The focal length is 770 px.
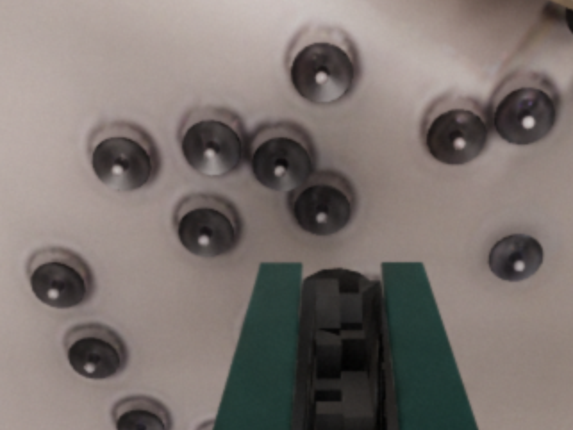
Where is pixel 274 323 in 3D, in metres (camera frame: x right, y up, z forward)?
(-0.001, -0.009, 0.063)

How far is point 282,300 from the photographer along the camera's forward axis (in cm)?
6.6

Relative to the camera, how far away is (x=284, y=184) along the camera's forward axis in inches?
6.34

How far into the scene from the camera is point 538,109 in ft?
0.496

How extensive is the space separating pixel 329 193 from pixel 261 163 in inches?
0.61

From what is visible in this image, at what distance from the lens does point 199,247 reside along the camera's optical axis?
16.9cm

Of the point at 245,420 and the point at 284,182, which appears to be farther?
the point at 284,182

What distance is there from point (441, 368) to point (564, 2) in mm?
57

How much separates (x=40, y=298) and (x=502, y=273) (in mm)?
104

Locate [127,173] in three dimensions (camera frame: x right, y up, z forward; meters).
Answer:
(-0.033, 0.008, 0.162)

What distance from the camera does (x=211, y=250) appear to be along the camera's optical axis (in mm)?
169

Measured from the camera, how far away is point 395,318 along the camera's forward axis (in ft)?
0.208

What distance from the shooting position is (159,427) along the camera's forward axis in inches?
7.59

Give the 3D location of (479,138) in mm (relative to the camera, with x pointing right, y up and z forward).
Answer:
(39, 16, 154)

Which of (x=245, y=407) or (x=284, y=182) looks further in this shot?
(x=284, y=182)

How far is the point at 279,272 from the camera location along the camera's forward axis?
7.1 cm

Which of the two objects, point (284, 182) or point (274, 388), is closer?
point (274, 388)

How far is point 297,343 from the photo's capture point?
6.1 centimetres
